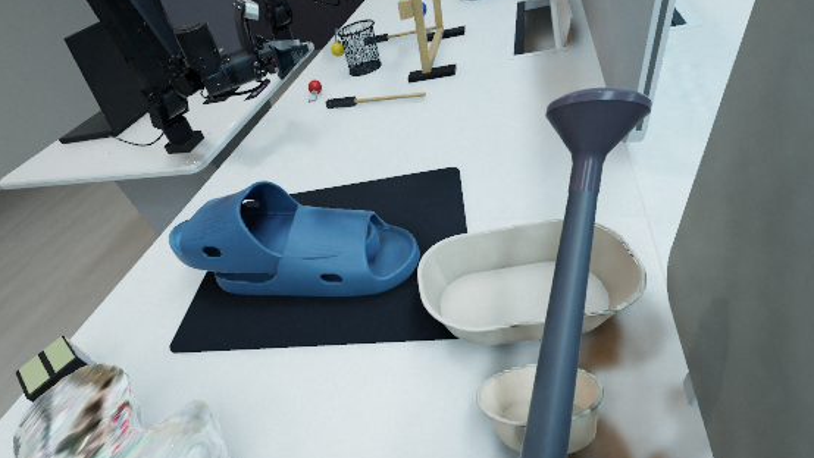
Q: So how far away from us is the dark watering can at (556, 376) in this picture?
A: Maybe 22.7cm.
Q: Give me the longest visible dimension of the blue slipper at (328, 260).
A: About 32.6cm, I think.
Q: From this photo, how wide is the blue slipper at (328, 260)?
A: About 12.8cm across.
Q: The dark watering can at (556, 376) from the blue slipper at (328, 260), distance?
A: Roughly 26.7cm.
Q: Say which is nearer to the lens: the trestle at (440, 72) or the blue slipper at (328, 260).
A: Closer: the blue slipper
